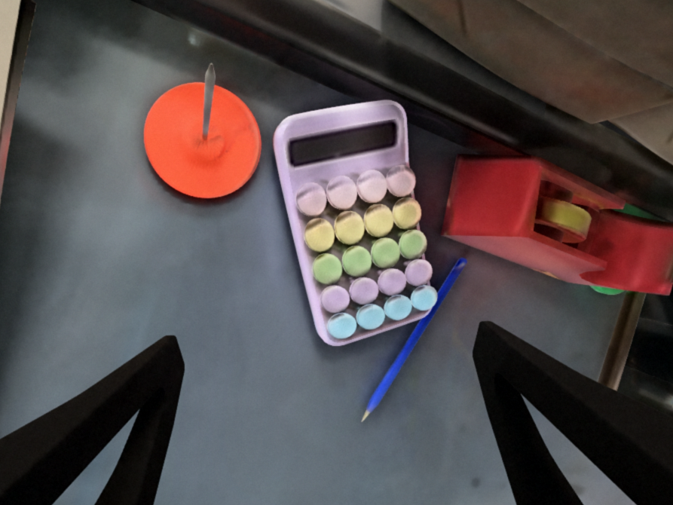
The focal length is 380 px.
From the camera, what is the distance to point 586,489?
0.374m

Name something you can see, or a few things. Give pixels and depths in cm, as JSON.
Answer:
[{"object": "blue pen", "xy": [452, 278], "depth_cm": 28.8}, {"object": "lilac calculator", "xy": [372, 241], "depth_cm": 25.3}, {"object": "orange receipt spike", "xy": [220, 157], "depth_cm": 22.4}, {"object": "red tape dispenser", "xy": [631, 250], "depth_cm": 27.3}]

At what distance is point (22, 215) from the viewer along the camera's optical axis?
20.5 centimetres

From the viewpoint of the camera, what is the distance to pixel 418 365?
0.297 meters

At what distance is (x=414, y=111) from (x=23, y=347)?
0.271 meters

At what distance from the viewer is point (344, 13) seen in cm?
21.6

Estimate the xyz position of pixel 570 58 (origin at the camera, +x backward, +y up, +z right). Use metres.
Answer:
(-0.211, 0.105, 0.126)

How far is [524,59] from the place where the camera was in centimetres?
22.4

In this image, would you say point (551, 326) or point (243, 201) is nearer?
point (243, 201)

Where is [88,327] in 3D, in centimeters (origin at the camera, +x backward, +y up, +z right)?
(-22.2, -4.4, -14.5)

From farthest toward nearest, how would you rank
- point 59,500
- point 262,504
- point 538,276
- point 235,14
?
point 538,276 → point 262,504 → point 59,500 → point 235,14

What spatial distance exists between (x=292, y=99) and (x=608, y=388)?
225 mm

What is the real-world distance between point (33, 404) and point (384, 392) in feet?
0.720

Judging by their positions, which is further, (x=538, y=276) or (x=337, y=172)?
(x=538, y=276)

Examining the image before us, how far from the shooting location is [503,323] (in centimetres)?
31.9

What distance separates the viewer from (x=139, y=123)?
0.717ft

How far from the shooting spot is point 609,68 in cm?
21.2

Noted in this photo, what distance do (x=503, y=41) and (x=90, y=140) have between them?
235 mm
